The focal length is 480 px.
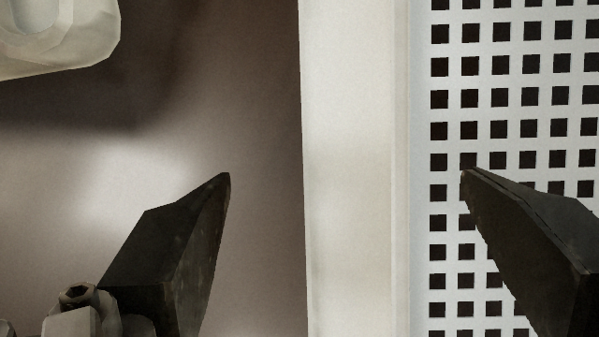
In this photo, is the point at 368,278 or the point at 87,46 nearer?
the point at 368,278

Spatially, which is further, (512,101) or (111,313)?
(512,101)

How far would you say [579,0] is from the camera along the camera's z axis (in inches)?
6.17

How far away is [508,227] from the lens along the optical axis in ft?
0.340

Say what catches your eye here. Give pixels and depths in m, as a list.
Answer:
- white perforated tray (361,191): 0.124 m

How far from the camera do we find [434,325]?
17.4 cm

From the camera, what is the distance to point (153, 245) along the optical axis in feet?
0.290

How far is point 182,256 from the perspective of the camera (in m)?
0.085

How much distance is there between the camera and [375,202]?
124 mm

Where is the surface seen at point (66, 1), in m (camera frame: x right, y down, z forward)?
(-0.069, -0.050, 0.143)

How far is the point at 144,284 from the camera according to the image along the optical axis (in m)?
0.078

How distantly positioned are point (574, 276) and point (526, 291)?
0.75 inches

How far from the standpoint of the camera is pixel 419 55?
16.0cm

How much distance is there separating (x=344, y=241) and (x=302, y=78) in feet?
0.146

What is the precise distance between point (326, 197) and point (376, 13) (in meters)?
0.047

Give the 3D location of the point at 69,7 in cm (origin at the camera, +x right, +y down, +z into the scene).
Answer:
(-6.9, -4.8, 14.4)

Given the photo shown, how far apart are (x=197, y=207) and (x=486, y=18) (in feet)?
0.380
